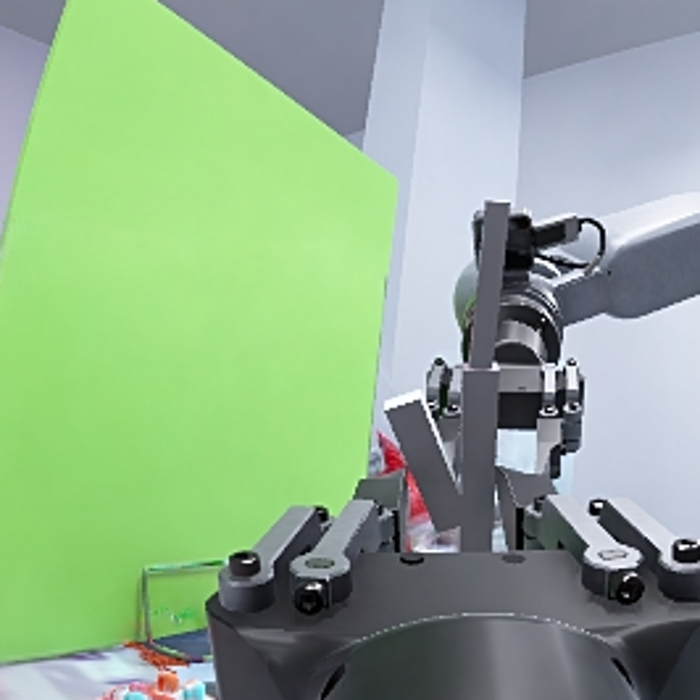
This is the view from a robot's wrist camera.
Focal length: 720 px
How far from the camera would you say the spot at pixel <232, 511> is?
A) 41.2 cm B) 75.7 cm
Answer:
B
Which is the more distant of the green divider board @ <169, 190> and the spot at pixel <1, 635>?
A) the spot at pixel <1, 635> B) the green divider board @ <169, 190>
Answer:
B
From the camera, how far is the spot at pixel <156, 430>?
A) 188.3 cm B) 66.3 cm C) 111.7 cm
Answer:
B
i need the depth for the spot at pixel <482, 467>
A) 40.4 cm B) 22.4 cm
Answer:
B
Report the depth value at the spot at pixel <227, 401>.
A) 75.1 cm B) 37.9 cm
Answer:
A
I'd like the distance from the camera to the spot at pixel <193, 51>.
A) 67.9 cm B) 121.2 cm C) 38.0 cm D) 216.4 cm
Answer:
A
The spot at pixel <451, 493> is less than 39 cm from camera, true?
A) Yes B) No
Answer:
A
